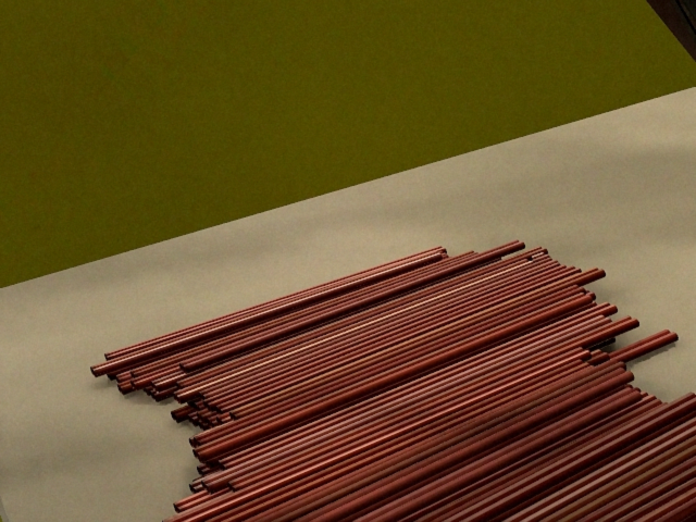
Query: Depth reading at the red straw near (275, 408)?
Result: 33.0cm
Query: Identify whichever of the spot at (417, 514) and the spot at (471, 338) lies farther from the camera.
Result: The spot at (471, 338)
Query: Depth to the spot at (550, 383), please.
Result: 32.5cm
